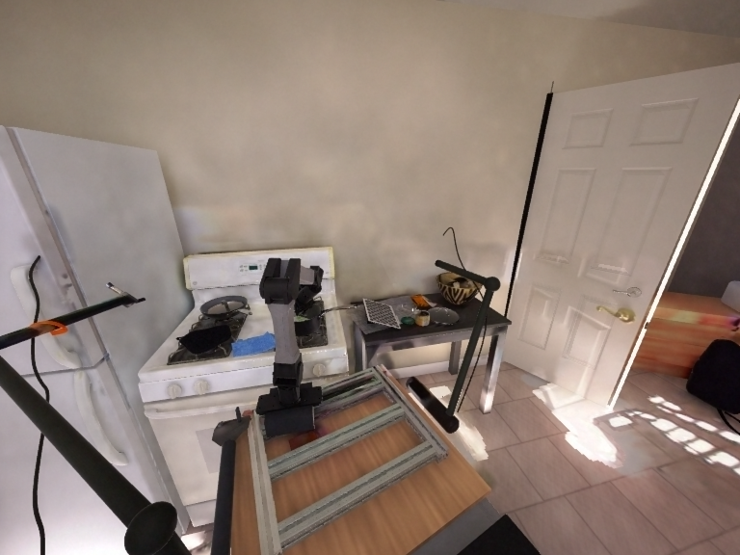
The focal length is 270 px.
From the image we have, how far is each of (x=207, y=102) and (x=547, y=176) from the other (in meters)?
2.08

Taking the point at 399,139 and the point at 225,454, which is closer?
the point at 225,454

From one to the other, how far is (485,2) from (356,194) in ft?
3.90

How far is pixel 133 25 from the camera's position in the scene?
1204mm

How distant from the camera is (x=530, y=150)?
1794 mm

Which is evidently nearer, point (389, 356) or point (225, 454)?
point (225, 454)

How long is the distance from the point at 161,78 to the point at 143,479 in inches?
68.34

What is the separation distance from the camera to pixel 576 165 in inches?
66.57

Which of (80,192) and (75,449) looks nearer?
(75,449)

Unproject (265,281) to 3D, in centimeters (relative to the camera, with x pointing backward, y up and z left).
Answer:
(-73.9, -1.2, 28.7)

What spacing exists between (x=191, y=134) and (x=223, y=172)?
0.22m

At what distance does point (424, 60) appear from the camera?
1.49m

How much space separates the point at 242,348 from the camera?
43.83 inches

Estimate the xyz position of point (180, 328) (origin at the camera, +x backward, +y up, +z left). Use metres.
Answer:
(-1.251, -0.235, 0.880)

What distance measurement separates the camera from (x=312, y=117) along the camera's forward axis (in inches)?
57.83

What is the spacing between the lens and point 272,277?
757 mm

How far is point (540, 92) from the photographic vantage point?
1.68 metres

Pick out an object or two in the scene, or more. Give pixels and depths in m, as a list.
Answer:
- open door (599, 186): 1.638 m
- grey frying pan (245, 301): 1.391 m
- black oven mitt (194, 345): 1.043 m
- blue cloth (249, 346): 1.126 m
